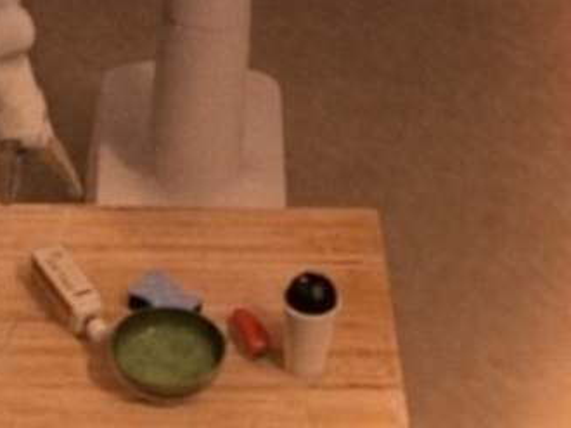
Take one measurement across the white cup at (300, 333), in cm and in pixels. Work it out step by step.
Real size ≈ 7.4 cm
Edges: (283, 332), (330, 337)
Size in pixels = √((330 − 283)² + (337 − 332)²) = 47 px
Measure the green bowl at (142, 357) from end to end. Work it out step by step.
Real size ≈ 18.7 cm
Edges: (109, 353), (226, 353)
Size in pixels = 226 − 109 = 117 px
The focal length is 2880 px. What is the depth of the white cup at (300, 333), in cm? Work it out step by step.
Distance from the camera = focal length × real size / size in pixels = 2880 × 7.4 / 47 = 453.4 cm
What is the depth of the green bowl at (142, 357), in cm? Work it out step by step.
Distance from the camera = focal length × real size / size in pixels = 2880 × 18.7 / 117 = 460.3 cm
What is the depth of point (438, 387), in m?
5.30
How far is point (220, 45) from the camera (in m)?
5.01
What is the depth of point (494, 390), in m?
5.30
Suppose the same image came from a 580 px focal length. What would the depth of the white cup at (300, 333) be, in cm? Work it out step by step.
Distance from the camera = focal length × real size / size in pixels = 580 × 7.4 / 47 = 91.3 cm
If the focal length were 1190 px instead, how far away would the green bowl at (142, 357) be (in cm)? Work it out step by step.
Distance from the camera = focal length × real size / size in pixels = 1190 × 18.7 / 117 = 190.2 cm
